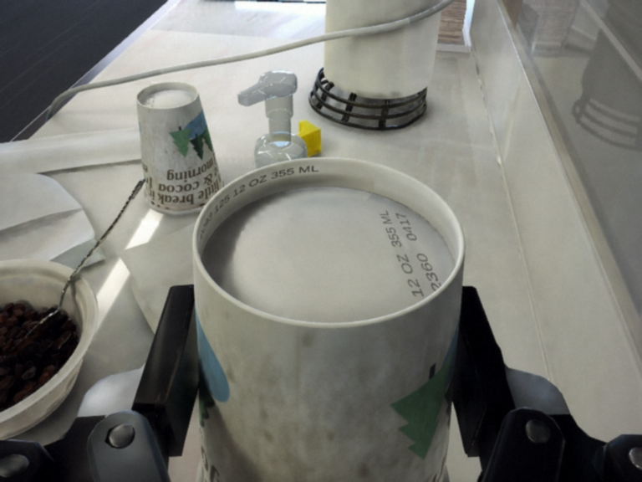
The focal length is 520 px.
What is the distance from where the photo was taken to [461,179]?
0.616 meters

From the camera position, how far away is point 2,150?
0.635 m

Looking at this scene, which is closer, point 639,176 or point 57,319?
point 639,176

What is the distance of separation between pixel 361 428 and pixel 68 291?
1.190 feet

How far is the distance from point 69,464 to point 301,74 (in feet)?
2.585

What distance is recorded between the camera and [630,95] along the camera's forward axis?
0.358m

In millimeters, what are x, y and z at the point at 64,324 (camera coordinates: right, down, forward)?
(-195, 63, 396)

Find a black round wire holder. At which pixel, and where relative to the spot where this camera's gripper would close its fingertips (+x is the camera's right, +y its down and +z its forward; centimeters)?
(386, 104), offset (8.4, -19.3, 52.9)

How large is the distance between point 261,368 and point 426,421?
0.043 m

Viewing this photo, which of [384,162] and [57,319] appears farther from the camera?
[384,162]

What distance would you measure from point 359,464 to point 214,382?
36 mm

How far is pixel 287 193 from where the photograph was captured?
13.9cm

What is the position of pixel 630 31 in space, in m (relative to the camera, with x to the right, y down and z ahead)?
(0.218, -0.147, 0.367)

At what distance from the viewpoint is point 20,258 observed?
0.491 meters

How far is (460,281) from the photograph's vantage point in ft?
0.352

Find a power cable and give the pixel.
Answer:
(359, 33)

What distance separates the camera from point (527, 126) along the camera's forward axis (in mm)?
558

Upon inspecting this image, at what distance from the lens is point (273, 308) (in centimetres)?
10.6

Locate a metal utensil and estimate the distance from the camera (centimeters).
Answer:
(38, 327), 37.5 centimeters

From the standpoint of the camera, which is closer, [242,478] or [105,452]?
[105,452]
